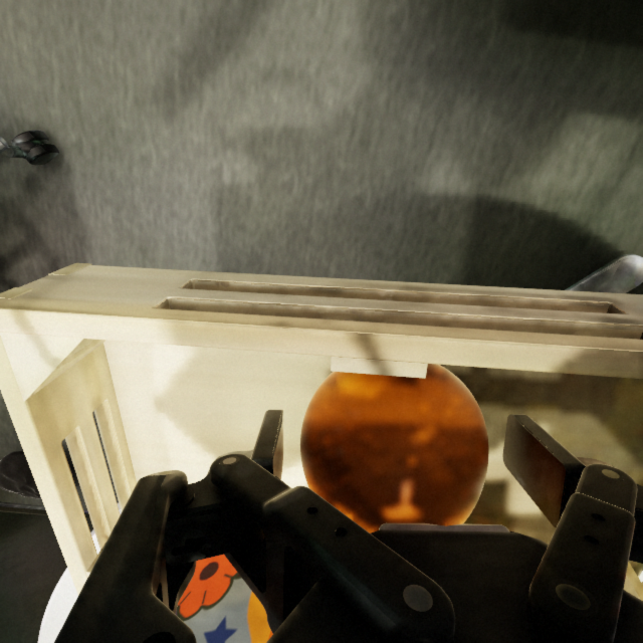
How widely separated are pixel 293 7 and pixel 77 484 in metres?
1.499

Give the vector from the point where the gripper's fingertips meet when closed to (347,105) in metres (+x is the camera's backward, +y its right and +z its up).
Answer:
(-0.622, 0.023, 0.470)

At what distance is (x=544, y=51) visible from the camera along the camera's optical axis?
71.8 centimetres

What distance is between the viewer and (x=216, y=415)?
0.660 ft

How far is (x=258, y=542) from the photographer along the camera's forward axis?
0.109m

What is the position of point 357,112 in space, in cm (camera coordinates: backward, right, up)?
(-79.2, 7.1, 41.9)

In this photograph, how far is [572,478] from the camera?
117 millimetres

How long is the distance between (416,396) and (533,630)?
6.8 cm

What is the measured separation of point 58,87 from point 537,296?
105.4cm

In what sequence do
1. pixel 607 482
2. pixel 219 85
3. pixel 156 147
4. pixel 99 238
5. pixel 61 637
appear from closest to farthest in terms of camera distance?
pixel 61 637
pixel 607 482
pixel 219 85
pixel 156 147
pixel 99 238

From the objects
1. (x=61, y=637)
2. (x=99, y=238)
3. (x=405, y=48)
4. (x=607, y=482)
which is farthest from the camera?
(x=99, y=238)

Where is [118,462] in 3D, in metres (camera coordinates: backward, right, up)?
(-0.213, -0.110, -0.076)

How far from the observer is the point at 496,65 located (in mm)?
735

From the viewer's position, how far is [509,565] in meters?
0.081

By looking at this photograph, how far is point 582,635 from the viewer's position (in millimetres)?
60

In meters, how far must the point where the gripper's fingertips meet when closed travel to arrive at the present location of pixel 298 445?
0.058

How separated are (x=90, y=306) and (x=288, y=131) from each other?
0.788 meters

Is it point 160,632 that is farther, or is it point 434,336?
point 434,336

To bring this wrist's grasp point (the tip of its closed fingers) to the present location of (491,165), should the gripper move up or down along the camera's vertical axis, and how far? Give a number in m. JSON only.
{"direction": "up", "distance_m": 0.357}

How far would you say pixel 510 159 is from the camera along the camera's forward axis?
0.795m

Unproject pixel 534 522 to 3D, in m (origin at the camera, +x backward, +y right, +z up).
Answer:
(-0.206, 0.111, -0.105)

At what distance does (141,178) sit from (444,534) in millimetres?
988

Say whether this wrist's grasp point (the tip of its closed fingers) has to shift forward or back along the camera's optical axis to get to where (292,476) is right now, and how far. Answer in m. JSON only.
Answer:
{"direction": "forward", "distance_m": 0.044}

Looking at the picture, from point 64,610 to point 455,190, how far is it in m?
0.867

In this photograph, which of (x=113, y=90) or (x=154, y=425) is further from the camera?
(x=113, y=90)

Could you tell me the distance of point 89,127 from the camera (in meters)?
0.862

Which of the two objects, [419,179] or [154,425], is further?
[419,179]
